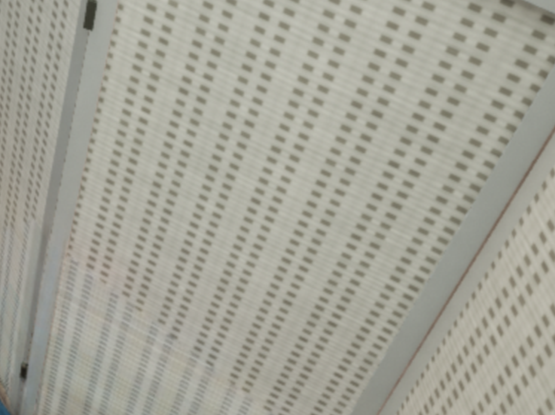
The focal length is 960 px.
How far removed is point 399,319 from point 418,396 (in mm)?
90

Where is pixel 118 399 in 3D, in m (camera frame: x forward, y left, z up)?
(1.405, 0.236, -0.285)

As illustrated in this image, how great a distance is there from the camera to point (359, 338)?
3.781 feet

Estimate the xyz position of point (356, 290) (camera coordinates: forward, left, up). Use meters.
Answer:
(1.110, -0.089, -0.095)

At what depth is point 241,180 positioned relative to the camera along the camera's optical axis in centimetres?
107.8

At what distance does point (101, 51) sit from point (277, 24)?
0.711ft

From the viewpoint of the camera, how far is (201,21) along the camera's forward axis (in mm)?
983

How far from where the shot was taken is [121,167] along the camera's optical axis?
3.739 ft

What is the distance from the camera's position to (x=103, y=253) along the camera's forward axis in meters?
1.237

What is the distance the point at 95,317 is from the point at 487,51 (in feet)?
2.223

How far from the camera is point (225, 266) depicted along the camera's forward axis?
1164 mm

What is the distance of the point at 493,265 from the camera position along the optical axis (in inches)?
38.57

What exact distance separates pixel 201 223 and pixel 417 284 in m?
0.259

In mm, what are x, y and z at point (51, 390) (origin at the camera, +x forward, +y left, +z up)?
(1462, 351, -285)

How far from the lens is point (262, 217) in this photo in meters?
1.097

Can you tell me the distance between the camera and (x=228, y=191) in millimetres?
1094
